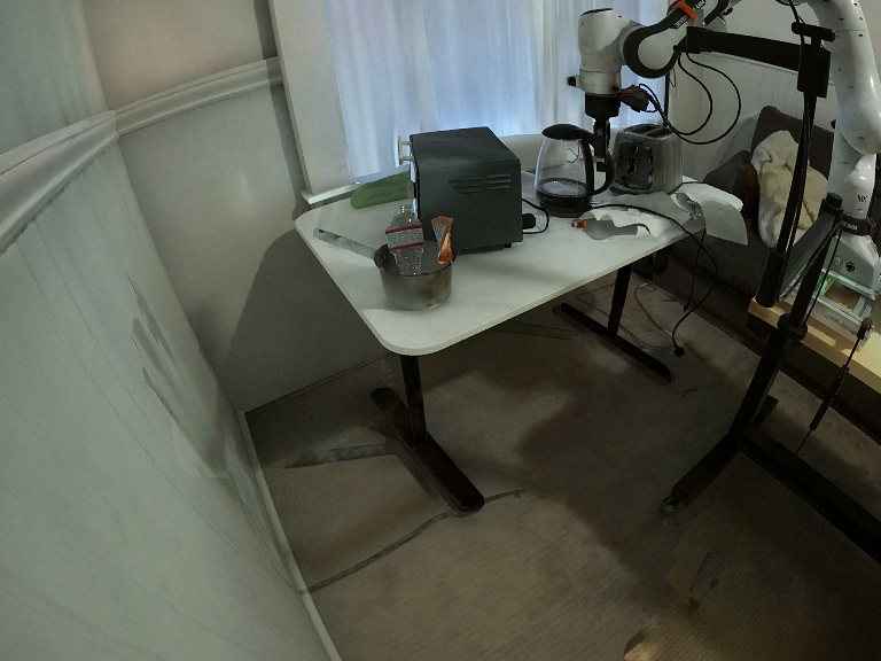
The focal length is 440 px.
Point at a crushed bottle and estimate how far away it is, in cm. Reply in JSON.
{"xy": [407, 255], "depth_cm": 81.1}
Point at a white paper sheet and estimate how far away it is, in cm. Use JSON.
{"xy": [732, 224], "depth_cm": 98.4}
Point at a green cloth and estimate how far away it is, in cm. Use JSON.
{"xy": [375, 191], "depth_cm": 125.1}
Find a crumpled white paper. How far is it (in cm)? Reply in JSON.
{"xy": [623, 218], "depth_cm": 93.2}
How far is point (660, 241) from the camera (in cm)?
93.6
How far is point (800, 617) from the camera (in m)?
0.767
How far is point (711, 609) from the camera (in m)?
0.878
